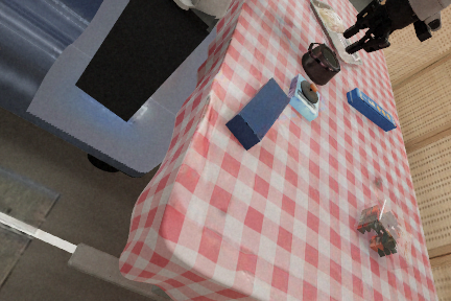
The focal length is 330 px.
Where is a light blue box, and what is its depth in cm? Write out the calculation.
Pixel: (294, 101)
Endpoints: (290, 84), (318, 112)
Size in pixels = sqrt((318 - 290)^2 + (112 - 84)^2) = 40 px
Real size ≈ 8.8 cm
Depth = focal length * real size / size in pixels = 330 * 8.8 / 40 = 72.6 cm
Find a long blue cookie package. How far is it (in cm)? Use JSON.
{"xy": [361, 101], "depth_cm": 94.5}
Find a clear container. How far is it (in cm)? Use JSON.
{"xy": [386, 252], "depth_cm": 66.0}
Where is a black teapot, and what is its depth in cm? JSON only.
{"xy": [316, 67], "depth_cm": 82.0}
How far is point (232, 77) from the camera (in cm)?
60.9
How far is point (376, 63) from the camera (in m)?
1.376
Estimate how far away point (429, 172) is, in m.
1.346
